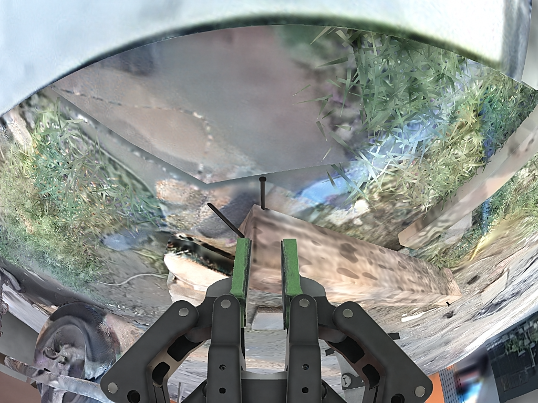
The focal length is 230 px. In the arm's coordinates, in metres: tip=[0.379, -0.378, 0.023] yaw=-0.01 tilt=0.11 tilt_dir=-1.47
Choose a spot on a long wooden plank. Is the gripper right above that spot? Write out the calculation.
Long wooden plank: at (503, 165)
Where the gripper would land: (266, 188)
Offset right in the picture ≈ 0.194 m
Offset up in the picture ≈ 0.056 m
Picture right, in the arm's axes = (cos(yaw), sin(yaw)) = (cos(-0.01), sin(-0.01)) = (1.000, -0.010)
Picture up, in the arm's axes = (-sin(yaw), cos(yaw)) = (0.010, 1.000)
Move = offset right × picture right + offset up × picture up = 0.194 × (1.000, -0.010) + 0.056 × (0.010, 1.000) = (0.195, 0.054) m
Goal = tip + move = (0.379, -0.378) + (0.195, 0.054) = (0.574, -0.324) m
Length of the move = √(0.195² + 0.054²) = 0.202 m
Lined up (within 0.02 m)? 0.202 ≥ 0.02, so no
